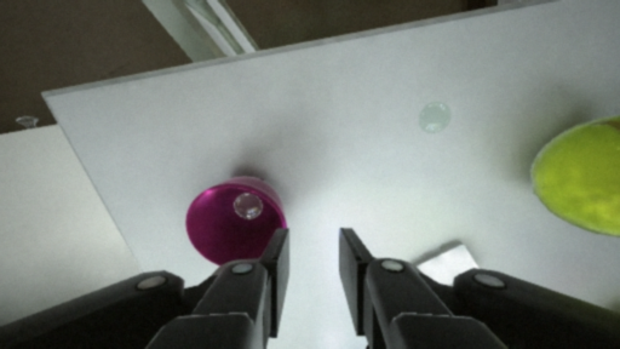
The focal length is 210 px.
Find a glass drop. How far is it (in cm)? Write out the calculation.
Location: (438, 119)
Endpoints: (434, 101), (434, 132)
Span in the image = 132 - 101 = 31 px
Real span: about 1.9 cm
Depth = focal length * real span / span in the image = 210 * 1.9 / 31 = 12.9 cm
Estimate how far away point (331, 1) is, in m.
0.997
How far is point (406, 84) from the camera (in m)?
0.128
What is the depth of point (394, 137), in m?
0.139
